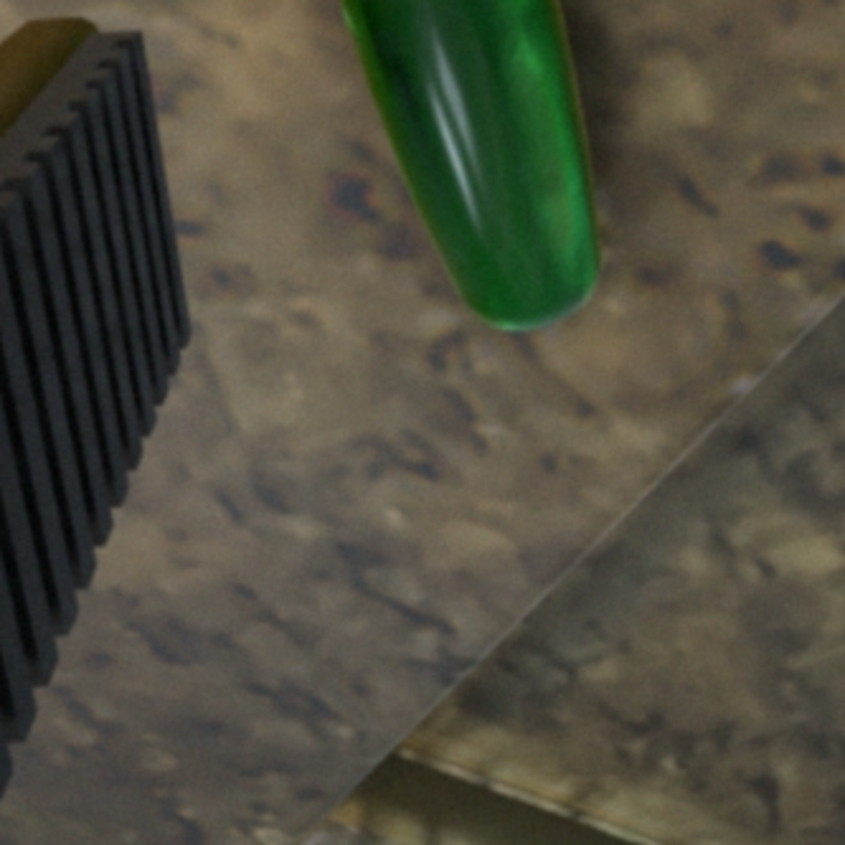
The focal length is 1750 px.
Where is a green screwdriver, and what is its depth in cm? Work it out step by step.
Pixel: (450, 16)
Opposite edges: (375, 107), (570, 55)
Apparent size = √((570 − 375)² + (107 − 55)²) = 202 px
True size ≈ 2.2 cm
Distance = focal length × true size ÷ apparent size = 1750 × 2.2 ÷ 202 = 19.1 cm
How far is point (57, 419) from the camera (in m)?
0.084
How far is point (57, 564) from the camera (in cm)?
8.3
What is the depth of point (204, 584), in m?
0.269
